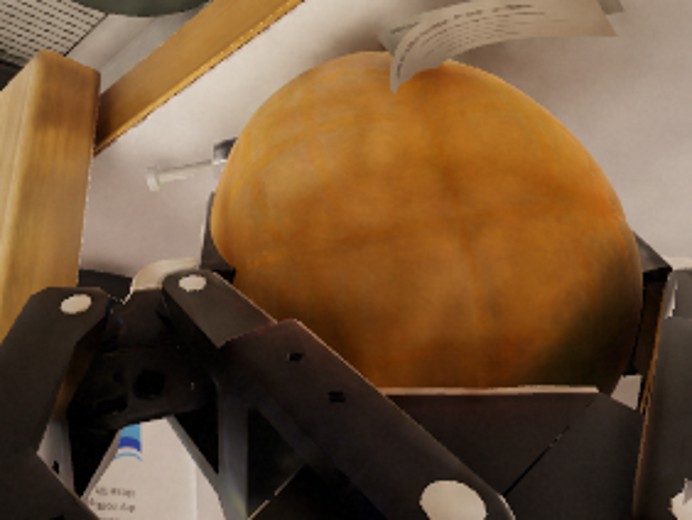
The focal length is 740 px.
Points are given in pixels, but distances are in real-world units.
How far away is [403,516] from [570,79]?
0.399 feet

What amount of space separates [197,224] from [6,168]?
0.076m

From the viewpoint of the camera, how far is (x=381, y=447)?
0.086 metres

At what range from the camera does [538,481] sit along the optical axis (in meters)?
0.094

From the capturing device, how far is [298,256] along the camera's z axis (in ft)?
0.395

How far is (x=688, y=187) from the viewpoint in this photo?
22.7 cm

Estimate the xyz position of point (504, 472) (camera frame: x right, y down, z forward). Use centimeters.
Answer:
(1.7, 2.4, 9.4)

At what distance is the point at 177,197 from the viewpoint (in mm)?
216

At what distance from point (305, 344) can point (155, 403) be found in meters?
0.035

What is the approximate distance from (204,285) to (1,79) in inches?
39.77

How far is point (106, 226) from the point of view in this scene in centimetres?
23.3

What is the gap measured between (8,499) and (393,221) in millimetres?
64

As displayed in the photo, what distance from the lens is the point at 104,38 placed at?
0.918 m

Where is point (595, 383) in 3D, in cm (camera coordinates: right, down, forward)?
(3.8, 1.9, 12.9)

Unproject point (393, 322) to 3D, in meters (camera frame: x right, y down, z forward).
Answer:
(0.006, 0.009, 0.116)

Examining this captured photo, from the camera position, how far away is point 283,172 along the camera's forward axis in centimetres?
12.4

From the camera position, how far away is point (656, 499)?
0.084 metres
